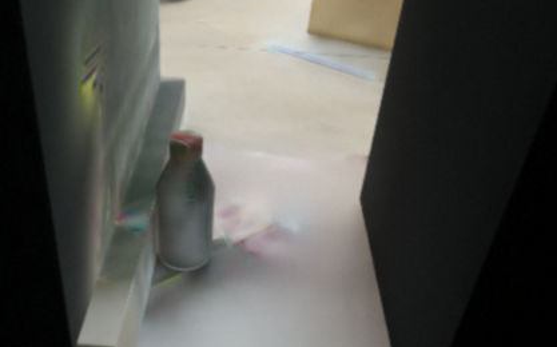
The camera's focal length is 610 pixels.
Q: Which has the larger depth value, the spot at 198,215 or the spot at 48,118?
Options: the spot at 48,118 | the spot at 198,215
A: the spot at 198,215
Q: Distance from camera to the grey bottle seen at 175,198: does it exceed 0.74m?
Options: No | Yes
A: No
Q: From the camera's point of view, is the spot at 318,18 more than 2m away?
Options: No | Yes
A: No
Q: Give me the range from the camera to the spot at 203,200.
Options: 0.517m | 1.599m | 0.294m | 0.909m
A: 0.517m
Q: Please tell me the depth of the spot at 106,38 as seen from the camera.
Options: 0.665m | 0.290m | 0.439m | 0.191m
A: 0.439m
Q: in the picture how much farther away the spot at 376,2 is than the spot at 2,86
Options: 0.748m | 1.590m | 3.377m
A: 0.748m
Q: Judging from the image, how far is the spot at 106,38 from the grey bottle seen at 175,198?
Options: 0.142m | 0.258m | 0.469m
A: 0.142m
